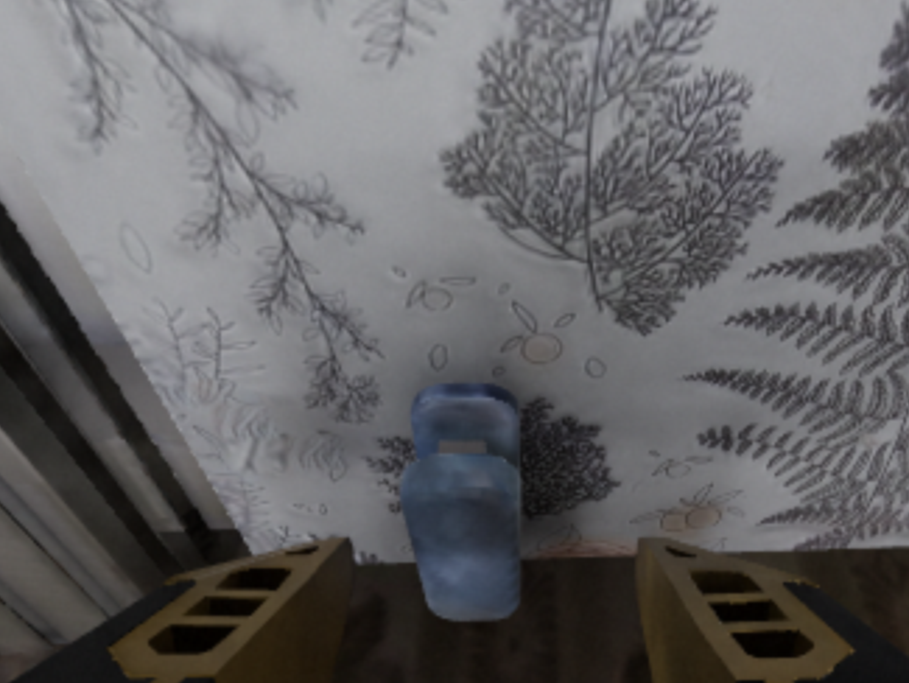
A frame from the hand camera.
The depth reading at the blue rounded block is fifteen centimetres.
